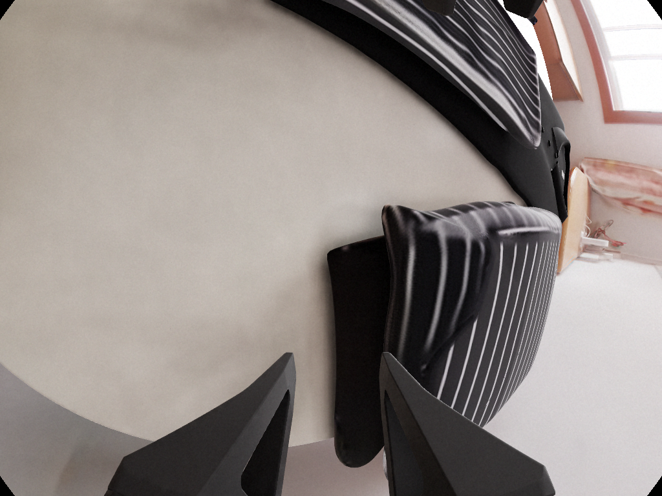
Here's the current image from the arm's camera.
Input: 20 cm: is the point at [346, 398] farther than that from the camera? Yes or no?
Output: No.
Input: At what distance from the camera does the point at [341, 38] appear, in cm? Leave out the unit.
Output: 12.6
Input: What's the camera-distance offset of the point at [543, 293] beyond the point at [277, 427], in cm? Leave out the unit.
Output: 11.3
